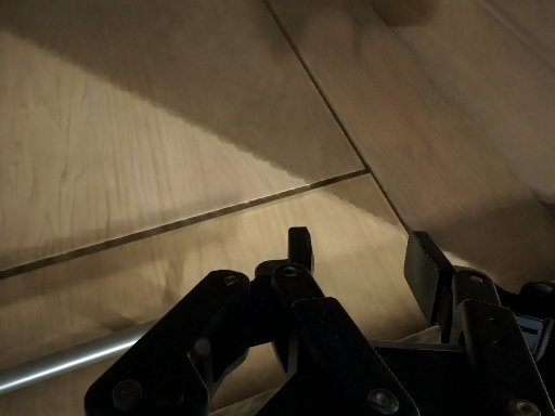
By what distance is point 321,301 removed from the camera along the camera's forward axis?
0.10 metres

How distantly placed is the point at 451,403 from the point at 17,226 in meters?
0.28

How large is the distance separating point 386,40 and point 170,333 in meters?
0.38

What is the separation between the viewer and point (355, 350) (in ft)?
0.28

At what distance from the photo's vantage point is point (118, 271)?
0.827 ft

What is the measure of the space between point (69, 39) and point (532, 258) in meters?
0.43

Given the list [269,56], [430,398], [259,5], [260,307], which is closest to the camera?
[430,398]

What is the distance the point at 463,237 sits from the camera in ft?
0.88

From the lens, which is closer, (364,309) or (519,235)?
(364,309)

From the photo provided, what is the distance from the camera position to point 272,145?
31.4 centimetres

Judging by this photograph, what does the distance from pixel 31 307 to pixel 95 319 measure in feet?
0.13

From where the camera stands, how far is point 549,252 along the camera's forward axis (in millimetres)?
264

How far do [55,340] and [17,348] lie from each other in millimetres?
20

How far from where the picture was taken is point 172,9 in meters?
0.42

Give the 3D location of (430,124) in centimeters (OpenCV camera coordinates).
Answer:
(12.5, -6.9, 32.8)

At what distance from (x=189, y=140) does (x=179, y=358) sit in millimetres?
249

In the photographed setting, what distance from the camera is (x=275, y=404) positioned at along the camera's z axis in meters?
0.08

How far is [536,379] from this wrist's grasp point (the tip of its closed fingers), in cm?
9.7

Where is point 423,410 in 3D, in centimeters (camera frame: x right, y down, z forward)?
(2.8, 3.9, 7.8)

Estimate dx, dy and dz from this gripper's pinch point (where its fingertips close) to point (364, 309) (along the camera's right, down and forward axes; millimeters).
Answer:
(19, 43, 69)

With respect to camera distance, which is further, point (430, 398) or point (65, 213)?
point (65, 213)

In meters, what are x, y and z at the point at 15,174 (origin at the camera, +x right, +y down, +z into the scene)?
(-0.191, -0.024, 0.294)

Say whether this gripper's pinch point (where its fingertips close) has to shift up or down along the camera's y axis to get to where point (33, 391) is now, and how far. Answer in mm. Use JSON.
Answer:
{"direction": "down", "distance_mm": 80}

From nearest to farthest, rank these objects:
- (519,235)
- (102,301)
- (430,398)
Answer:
(430,398), (102,301), (519,235)

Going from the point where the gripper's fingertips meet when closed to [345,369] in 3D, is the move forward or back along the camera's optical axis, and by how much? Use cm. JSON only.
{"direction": "back", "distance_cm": 9.3}

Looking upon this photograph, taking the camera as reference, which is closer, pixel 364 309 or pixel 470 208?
pixel 364 309

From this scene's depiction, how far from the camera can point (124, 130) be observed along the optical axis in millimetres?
320
